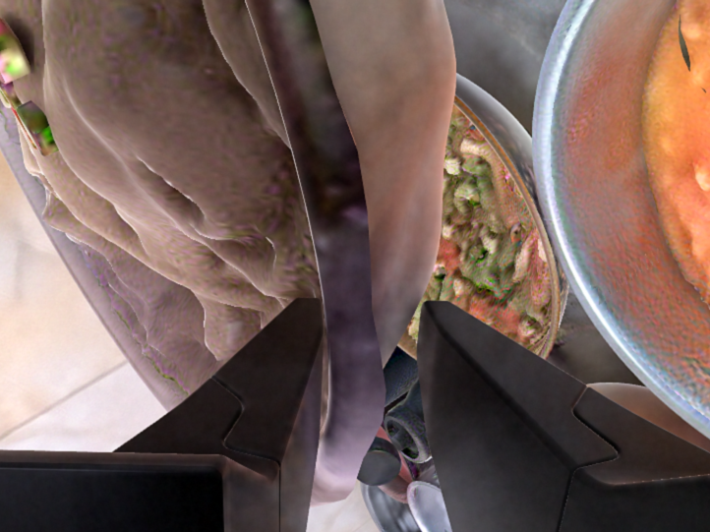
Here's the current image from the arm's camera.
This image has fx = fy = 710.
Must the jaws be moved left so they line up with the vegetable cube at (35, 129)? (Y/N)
Y
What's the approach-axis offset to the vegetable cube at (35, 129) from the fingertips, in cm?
3.2 cm
